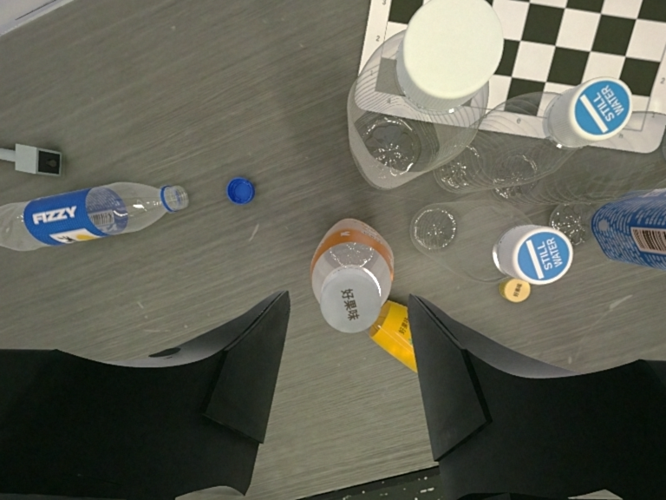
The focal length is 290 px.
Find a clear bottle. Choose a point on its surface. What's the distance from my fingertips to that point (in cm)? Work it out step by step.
Where the fingertips would meet: pixel (347, 288), depth ≈ 14.0 cm
Clear bottle: pixel (442, 240), depth ≈ 21.8 cm
Forward = object depth - fingertip depth = 21.8 - 14.0 = 7.8 cm
Right of the fingertips ≈ 7.5 cm
Down from the fingertips ≈ -2.5 cm
Distance = √(forward² + right² + down²) = √(7.8² + 7.5² + (-2.5)²) = 11.1 cm
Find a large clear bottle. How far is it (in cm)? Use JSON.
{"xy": [405, 136], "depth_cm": 16.3}
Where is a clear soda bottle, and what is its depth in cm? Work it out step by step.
Location: (139, 200)
Edge pixels: (88, 188), (97, 237)
Span in pixels = √((97 - 88)² + (237 - 188)²) = 50 px
Real span ≈ 5.6 cm
Distance from the camera = focal length · real span / span in pixels = 290 · 5.6 / 50 = 32.5 cm
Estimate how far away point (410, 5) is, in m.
0.32
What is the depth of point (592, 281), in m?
0.35
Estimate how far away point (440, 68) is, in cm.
12.2
